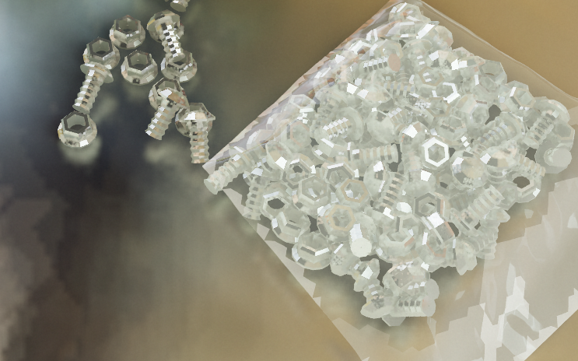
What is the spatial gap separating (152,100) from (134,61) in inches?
0.60

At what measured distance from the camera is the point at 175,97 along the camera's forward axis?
244mm

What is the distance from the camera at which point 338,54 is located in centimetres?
26.4

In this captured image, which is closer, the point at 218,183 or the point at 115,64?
the point at 218,183

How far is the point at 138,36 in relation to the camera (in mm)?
266

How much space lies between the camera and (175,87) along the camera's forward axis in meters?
0.256

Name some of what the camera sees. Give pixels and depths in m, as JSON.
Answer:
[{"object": "silver bolt", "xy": [194, 117], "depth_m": 0.241}]

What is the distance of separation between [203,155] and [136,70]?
0.118ft

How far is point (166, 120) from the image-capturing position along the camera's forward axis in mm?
247

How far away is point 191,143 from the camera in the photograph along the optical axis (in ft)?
0.804

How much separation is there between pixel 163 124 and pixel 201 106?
1.3 cm

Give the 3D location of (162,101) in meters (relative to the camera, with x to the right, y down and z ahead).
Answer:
(-0.037, -0.023, 0.247)

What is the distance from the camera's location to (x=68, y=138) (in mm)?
245

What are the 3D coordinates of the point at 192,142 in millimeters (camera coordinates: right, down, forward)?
(-28, -11, 245)

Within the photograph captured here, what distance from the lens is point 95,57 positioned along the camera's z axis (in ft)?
0.844
